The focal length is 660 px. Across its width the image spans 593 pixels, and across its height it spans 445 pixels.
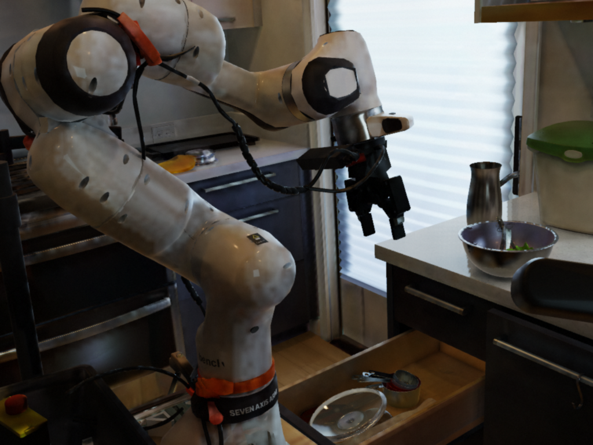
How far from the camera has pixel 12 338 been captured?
2.139 metres

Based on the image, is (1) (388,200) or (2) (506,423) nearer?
(1) (388,200)

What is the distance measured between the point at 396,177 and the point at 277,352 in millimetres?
2053

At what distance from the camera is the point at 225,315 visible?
0.879 meters

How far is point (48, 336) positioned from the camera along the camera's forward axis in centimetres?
221.4

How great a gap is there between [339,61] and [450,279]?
60.5 centimetres

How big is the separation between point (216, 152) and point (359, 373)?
4.992ft

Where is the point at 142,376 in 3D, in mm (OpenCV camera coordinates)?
(-578, 578, 2469)

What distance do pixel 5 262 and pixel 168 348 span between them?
61.63 inches

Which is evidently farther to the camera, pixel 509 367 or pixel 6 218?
pixel 509 367

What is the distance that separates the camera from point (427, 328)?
1.529 m

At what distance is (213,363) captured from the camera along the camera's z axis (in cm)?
93.1

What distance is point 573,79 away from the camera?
5.796 feet

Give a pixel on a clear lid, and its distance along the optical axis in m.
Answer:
(362, 406), 1.386 m

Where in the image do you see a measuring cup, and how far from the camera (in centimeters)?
(402,376), 150.9 centimeters

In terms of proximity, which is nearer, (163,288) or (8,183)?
(8,183)

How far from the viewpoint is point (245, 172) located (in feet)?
8.699

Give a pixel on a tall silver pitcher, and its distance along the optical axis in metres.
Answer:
(478, 200), 1.599 metres

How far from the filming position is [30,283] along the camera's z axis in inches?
84.17

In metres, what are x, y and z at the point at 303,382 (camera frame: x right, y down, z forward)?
(0.016, 0.347, 1.435)
